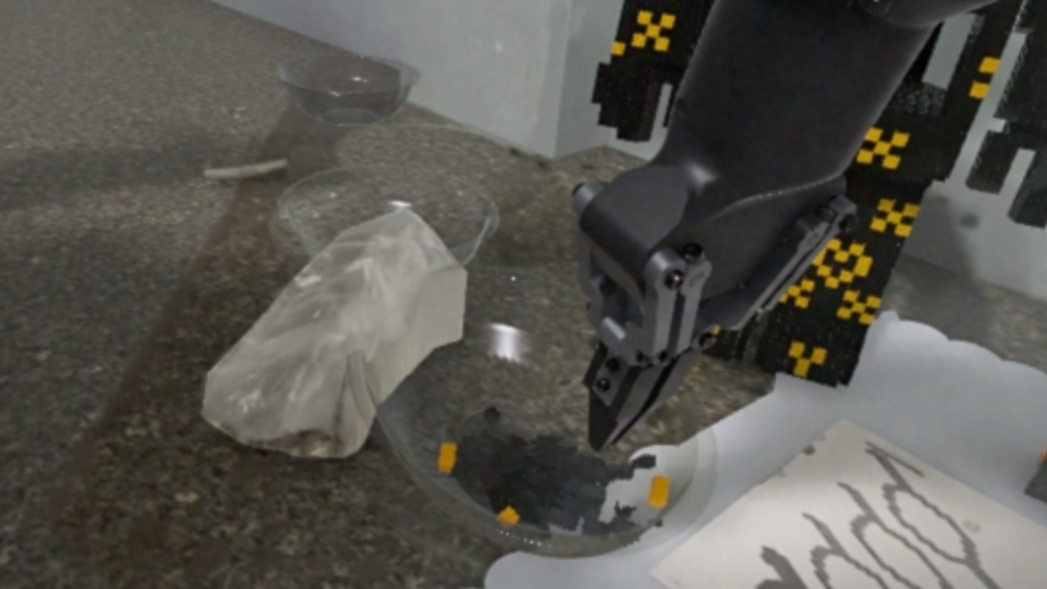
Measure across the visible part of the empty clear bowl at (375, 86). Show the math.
True span ≈ 13.6 cm
Opposite edges: (287, 89), (410, 89)
Span in the image = 410 - 287 = 123 px
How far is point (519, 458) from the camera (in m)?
0.411
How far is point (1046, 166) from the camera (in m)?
0.410
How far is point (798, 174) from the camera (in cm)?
19.3
